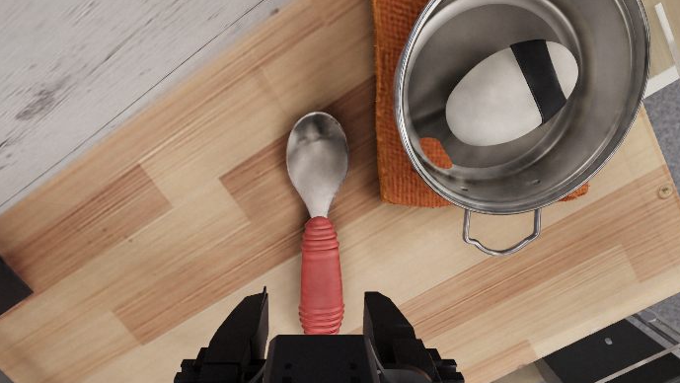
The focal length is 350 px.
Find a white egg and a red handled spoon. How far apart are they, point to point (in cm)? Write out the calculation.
White egg: pixel (510, 79), depth ≈ 13.1 cm
Red handled spoon: pixel (320, 288), depth ≈ 18.7 cm
Offset across the image ≈ 11.6 cm
Depth offset = 18.7 - 13.1 = 5.6 cm
Total distance = sqrt(offset across the image^2 + depth offset^2) = sqrt(11.6^2 + 5.6^2) = 12.9 cm
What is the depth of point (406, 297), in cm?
20.8
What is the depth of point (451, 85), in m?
0.17
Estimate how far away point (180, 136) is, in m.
0.18
